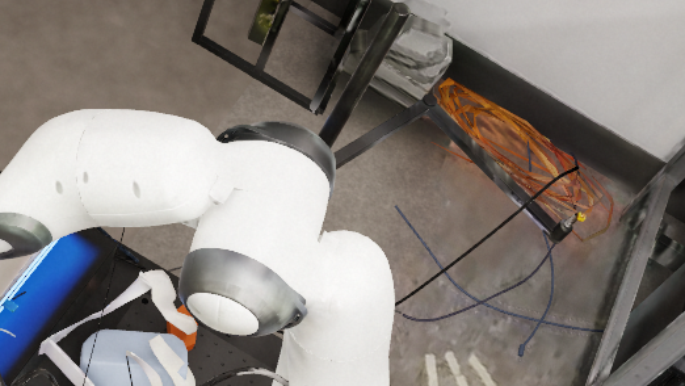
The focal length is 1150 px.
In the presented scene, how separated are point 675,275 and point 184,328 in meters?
1.478

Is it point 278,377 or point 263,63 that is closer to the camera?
point 278,377

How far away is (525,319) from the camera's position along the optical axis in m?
2.959

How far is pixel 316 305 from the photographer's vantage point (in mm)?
1078

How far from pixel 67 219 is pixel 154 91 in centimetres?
195.5

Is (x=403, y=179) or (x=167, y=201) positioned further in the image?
(x=403, y=179)

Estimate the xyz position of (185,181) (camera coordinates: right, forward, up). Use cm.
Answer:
(-13.8, 100.8, 1.0)

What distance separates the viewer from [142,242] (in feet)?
8.883

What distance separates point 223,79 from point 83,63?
1.222 feet

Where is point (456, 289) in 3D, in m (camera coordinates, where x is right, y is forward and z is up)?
(0.291, 2.939, -0.248)

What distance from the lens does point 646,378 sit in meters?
2.387

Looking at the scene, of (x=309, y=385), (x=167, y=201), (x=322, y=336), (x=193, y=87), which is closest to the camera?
(x=167, y=201)

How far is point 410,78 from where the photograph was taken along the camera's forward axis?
10.430ft

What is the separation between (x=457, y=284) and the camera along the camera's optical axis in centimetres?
294.1

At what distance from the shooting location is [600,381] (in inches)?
103.24

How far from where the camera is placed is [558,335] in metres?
2.965

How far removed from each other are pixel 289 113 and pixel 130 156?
6.865 feet
